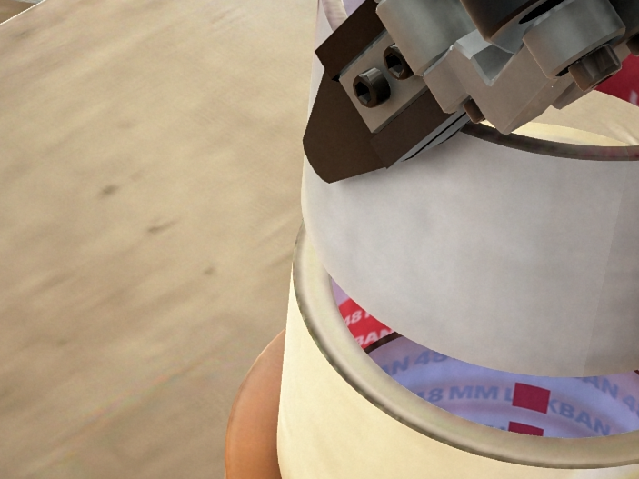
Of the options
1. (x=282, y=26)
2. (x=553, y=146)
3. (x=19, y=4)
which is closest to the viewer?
(x=553, y=146)

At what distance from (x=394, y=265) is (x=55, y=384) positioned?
0.225 meters

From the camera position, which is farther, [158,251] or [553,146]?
[158,251]

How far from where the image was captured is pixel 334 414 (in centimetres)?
38.0

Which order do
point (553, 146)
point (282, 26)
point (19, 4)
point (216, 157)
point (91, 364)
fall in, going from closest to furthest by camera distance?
1. point (553, 146)
2. point (91, 364)
3. point (216, 157)
4. point (282, 26)
5. point (19, 4)

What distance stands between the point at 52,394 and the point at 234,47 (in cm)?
15.1

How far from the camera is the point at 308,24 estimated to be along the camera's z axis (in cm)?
67.4

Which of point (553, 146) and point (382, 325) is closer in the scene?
point (553, 146)

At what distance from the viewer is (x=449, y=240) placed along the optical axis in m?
0.339

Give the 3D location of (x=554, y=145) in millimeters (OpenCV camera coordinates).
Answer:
(34, -14, 322)

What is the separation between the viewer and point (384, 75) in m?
0.308

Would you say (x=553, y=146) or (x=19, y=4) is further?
(x=19, y=4)

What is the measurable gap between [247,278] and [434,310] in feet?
0.800

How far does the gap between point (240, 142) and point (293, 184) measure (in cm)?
2.3

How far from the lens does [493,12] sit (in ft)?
0.764

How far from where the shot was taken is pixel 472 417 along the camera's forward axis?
0.471 meters

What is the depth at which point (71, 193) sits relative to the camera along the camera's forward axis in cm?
61.2

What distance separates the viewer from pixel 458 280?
0.343 metres

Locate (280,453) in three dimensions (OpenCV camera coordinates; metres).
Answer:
(-0.007, 0.040, 0.415)

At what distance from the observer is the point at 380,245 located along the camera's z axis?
349 millimetres

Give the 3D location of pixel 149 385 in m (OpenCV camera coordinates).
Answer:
(-0.043, 0.037, 0.559)

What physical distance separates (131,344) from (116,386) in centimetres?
1.5

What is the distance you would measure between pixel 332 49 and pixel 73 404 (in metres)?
0.256
